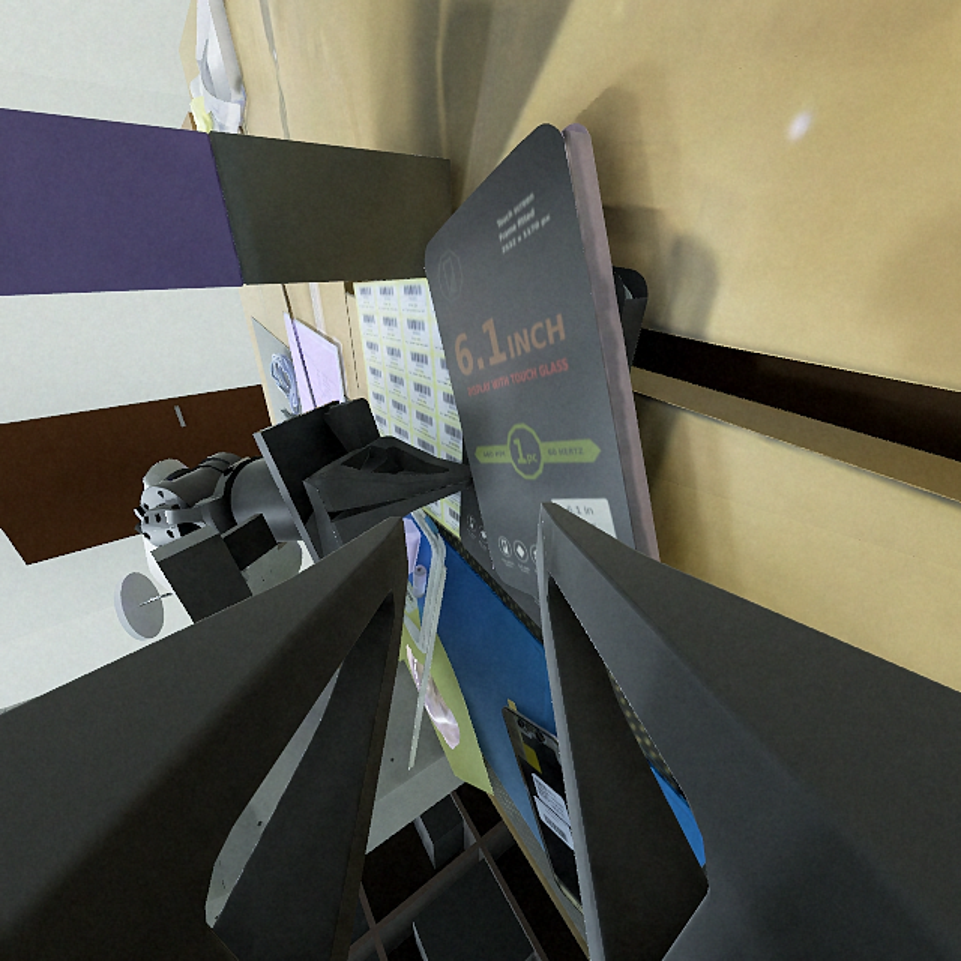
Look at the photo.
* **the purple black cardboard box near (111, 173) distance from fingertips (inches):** 6.9
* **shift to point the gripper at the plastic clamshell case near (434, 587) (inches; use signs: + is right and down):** (-1.4, 7.4)
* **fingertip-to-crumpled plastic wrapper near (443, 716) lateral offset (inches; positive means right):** -1.3
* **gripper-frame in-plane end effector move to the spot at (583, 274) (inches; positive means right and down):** (1.3, -1.7)
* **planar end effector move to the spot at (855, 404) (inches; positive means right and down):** (4.2, -0.5)
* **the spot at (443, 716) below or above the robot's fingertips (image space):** below
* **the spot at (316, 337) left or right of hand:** left
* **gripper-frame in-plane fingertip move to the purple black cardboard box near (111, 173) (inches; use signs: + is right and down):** (-4.7, -2.8)
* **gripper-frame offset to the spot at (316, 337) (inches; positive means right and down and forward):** (-6.9, 1.6, 16.0)
